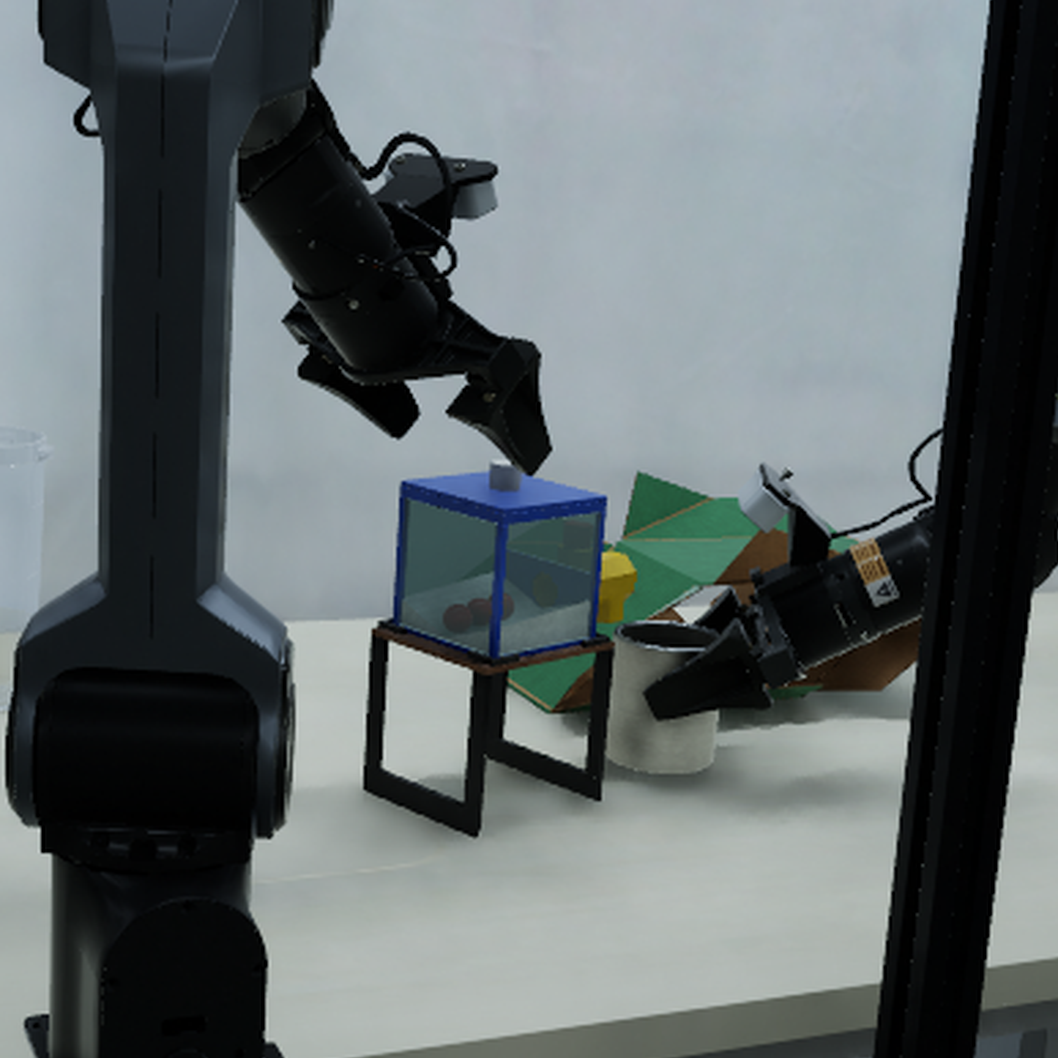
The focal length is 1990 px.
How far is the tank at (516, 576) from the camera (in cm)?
114.5
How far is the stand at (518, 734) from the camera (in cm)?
117.3
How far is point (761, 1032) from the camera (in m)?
0.96
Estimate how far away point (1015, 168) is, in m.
0.71
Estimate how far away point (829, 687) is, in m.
1.44
